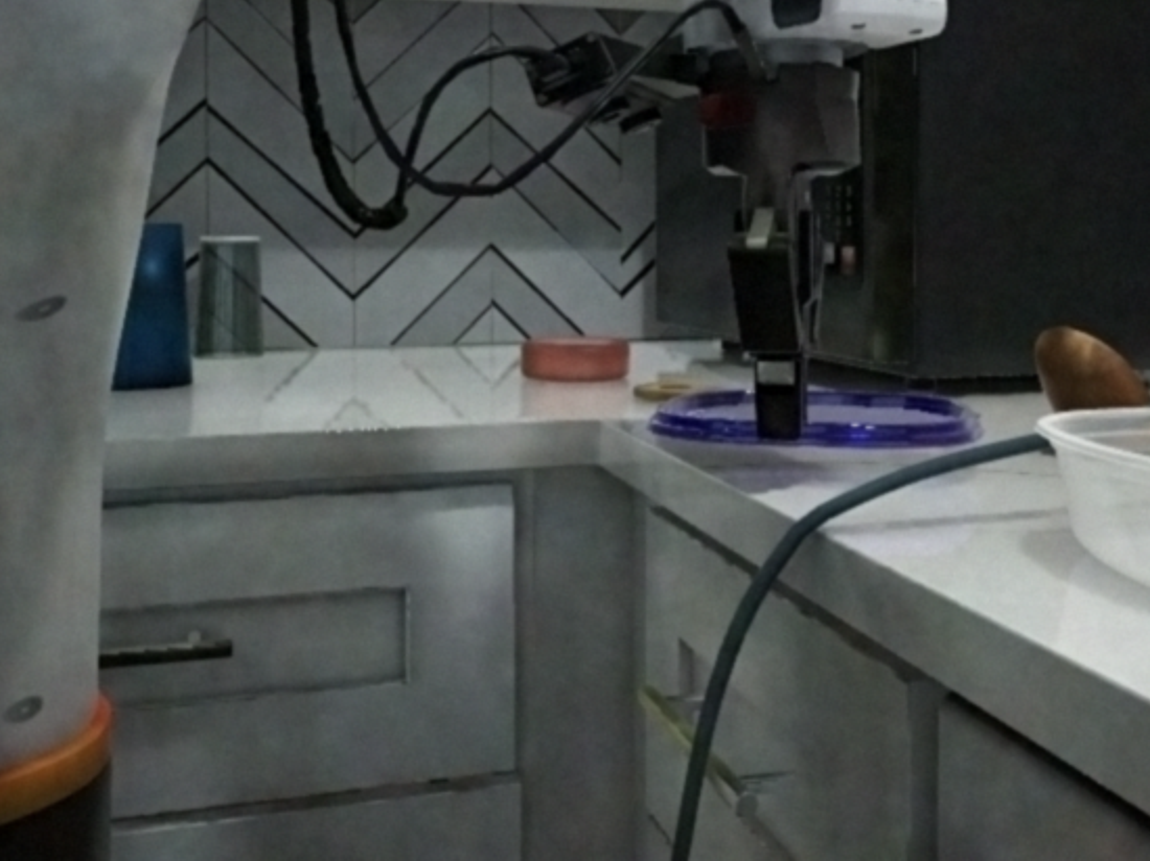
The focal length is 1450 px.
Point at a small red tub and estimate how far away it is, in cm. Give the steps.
Pixel: (559, 360)
Opposite edges: (520, 358), (628, 358)
Size in pixels = 628 - 520 = 108 px
Actual size: about 9.0 cm
Depth = focal length * actual size / size in pixels = 1450 * 9.0 / 108 = 120.8 cm
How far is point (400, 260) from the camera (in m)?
1.542
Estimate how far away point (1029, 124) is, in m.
1.079
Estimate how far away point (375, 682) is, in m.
0.928
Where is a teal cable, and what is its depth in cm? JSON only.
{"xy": [977, 456], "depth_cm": 60.0}
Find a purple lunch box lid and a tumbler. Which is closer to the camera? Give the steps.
Purple lunch box lid: pixel (950, 423), depth: about 69.4 cm
Tumbler: pixel (224, 335), depth: about 139.7 cm
Depths: 69.4 < 139.7
Answer: purple lunch box lid
